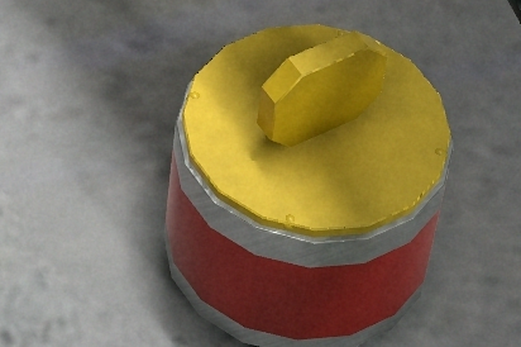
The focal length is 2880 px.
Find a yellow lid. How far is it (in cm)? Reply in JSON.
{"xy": [299, 99], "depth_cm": 50.8}
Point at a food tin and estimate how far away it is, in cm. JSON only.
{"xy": [252, 272], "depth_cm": 51.8}
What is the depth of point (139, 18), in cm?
58.6
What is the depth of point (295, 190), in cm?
51.1
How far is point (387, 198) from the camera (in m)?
0.511
